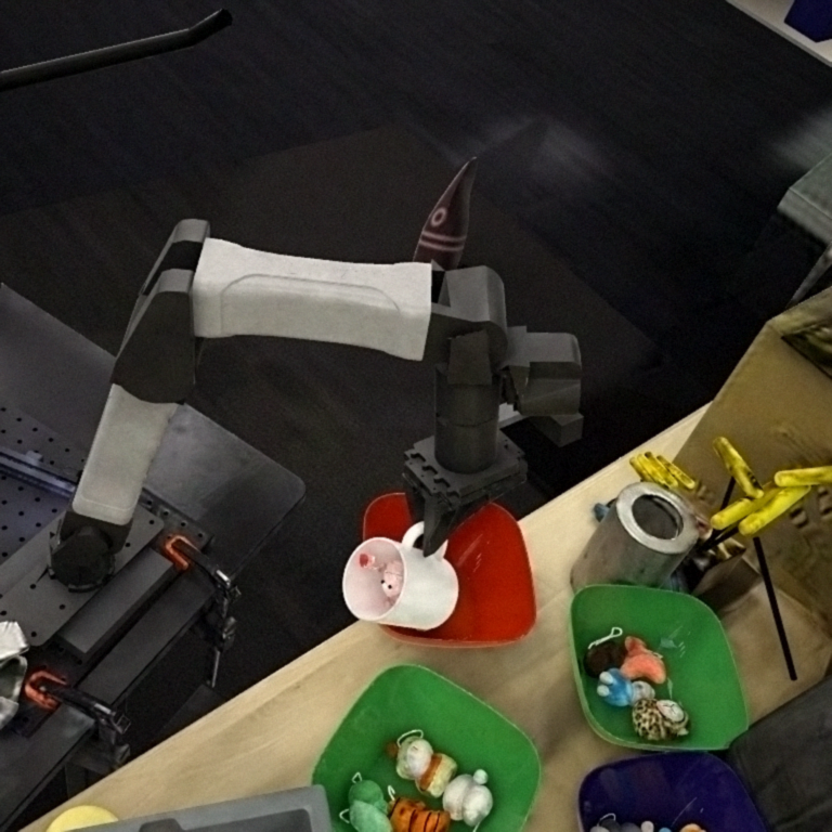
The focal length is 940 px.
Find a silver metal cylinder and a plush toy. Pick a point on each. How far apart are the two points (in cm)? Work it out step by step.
Silver metal cylinder: at (648, 547), depth ≈ 106.4 cm
Plush toy: at (438, 765), depth ≈ 95.8 cm
Offset in the image plane ≈ 31.8 cm
Depth offset = 106.4 - 95.8 = 10.6 cm
Straight-line distance = √(offset in the image plane² + depth offset²) = √(31.8² + 10.6²) = 33.5 cm
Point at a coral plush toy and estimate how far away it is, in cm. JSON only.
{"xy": [636, 654], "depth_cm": 111.1}
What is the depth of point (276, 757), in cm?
95.9
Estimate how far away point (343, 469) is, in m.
2.379
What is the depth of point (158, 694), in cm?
187.6
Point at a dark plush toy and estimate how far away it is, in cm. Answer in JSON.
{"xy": [596, 661], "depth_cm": 108.8}
